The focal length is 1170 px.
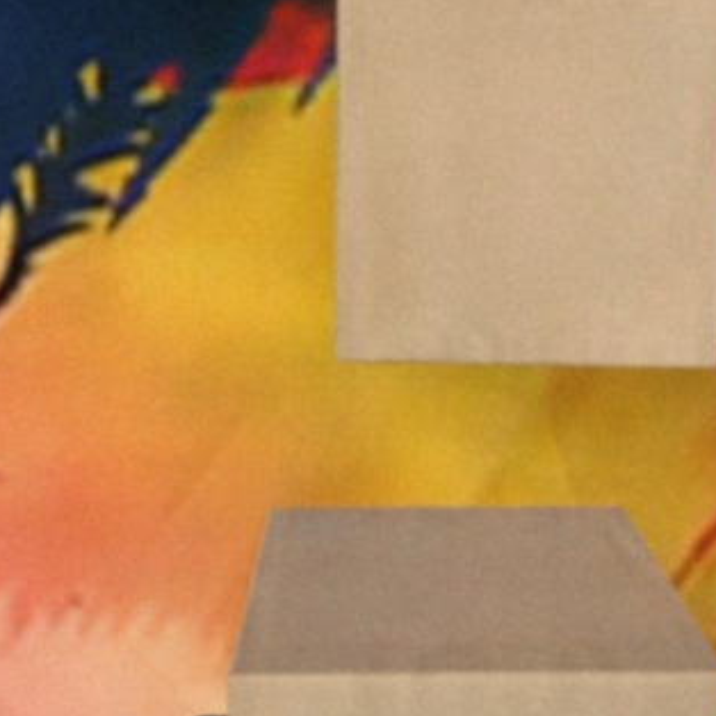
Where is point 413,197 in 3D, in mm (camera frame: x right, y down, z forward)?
(8, -24, 172)

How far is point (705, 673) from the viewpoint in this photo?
5.35 inches

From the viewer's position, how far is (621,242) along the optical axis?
0.172 m

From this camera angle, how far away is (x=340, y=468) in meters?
0.241

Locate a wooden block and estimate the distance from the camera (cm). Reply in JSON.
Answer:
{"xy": [502, 117], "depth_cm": 17.0}

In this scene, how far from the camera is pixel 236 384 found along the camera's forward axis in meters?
0.239

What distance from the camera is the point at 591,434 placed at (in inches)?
9.38

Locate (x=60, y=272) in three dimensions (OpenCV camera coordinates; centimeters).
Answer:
(-6.0, -1.7, 23.6)

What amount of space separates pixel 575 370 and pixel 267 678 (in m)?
0.119

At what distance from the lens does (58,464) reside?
0.243 metres

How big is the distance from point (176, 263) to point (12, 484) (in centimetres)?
5.8

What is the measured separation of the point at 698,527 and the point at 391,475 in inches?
2.54

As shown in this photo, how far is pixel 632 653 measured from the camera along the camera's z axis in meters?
0.141

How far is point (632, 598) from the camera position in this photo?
0.156 m

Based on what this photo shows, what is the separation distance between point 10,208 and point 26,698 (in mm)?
105
